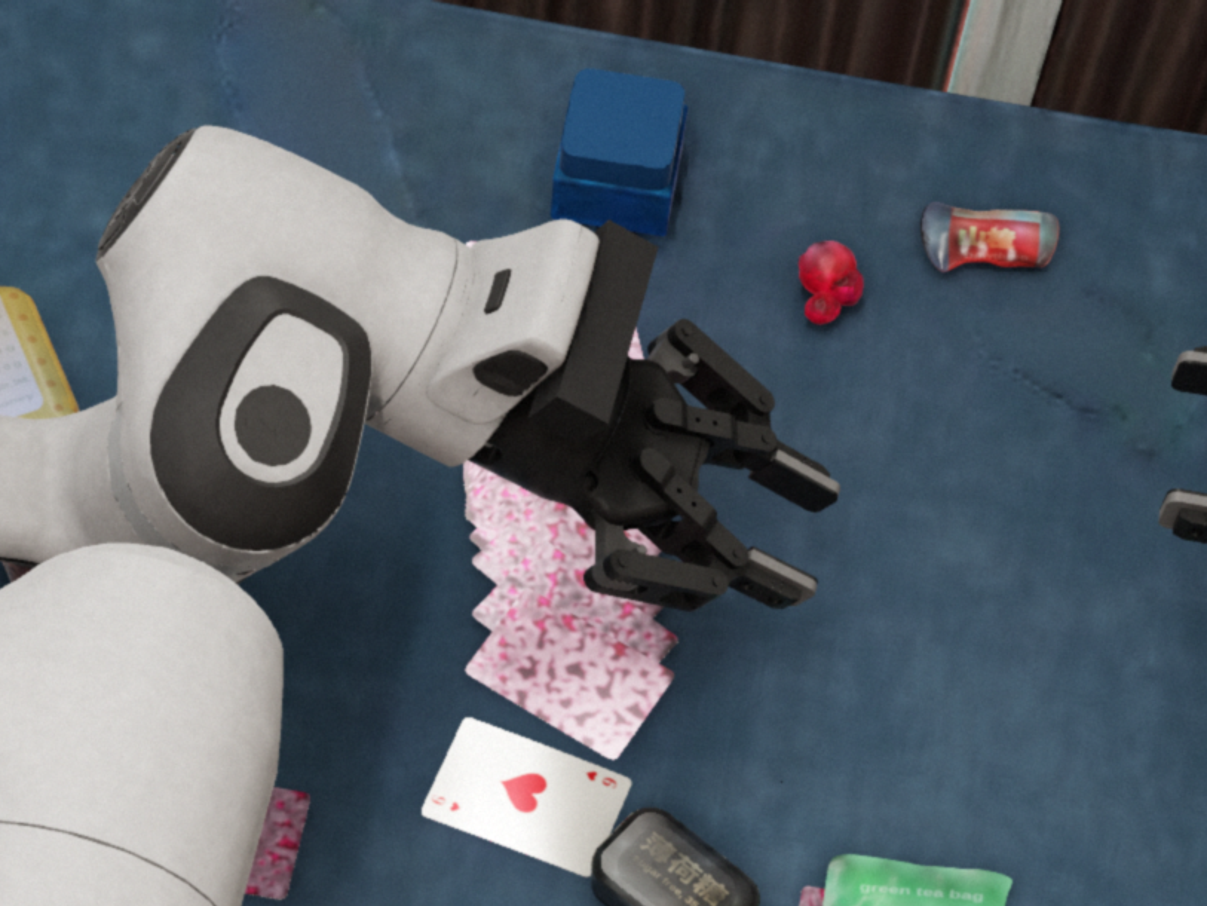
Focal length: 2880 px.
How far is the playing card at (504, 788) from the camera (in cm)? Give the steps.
True size: about 8.6 cm
Endpoints: (442, 765), (612, 828)
Size in pixels = sqrt((612 - 442)^2 + (828 - 765)^2) = 181 px
Depth = focal length * true size / size in pixels = 2880 * 8.6 / 181 = 136.8 cm
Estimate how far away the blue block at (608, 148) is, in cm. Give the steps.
True size: about 6.5 cm
Endpoints: (561, 141), (679, 161)
Size in pixels = sqrt((679 - 561)^2 + (161 - 141)^2) = 120 px
Depth = focal length * true size / size in pixels = 2880 * 6.5 / 120 = 156.0 cm
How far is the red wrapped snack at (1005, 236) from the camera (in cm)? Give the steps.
True size: about 7.2 cm
Endpoints: (922, 236), (1058, 236)
Size in pixels = 1058 - 922 = 136 px
Depth = focal length * true size / size in pixels = 2880 * 7.2 / 136 = 152.5 cm
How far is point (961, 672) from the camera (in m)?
1.393
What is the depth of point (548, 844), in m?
1.345
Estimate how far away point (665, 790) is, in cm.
136.1
